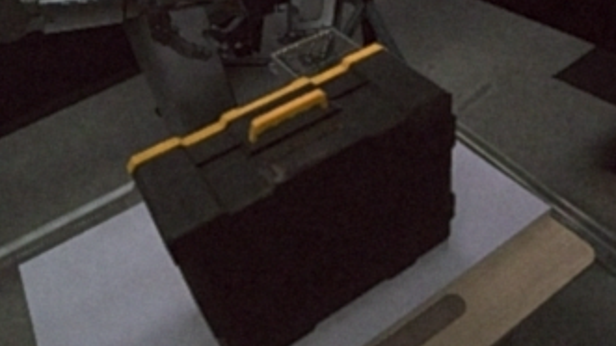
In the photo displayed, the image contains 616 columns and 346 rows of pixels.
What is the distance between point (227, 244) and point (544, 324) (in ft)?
4.109

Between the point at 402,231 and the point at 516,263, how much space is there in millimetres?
214

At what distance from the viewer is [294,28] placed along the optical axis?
0.958 meters

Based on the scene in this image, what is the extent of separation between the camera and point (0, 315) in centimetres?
189.6

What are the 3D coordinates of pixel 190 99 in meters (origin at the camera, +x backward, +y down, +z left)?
(-1.201, -0.170, 0.262)

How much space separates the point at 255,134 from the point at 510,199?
1.657 ft

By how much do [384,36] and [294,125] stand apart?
157.1 cm

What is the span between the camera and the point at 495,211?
2.962ft

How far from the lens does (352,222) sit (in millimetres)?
706

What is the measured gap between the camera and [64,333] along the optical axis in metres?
0.883

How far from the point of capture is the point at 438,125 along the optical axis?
684 millimetres

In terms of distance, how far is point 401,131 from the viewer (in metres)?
0.651

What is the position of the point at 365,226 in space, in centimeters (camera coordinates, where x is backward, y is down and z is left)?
(-72.7, 6.9, -7.9)

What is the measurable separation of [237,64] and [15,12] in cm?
198.8

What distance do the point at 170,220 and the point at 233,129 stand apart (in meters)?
0.149

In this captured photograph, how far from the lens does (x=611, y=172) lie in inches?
73.50

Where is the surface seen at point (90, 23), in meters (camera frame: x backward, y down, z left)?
(-0.630, -0.180, 0.258)

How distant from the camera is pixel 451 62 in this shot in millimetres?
2477
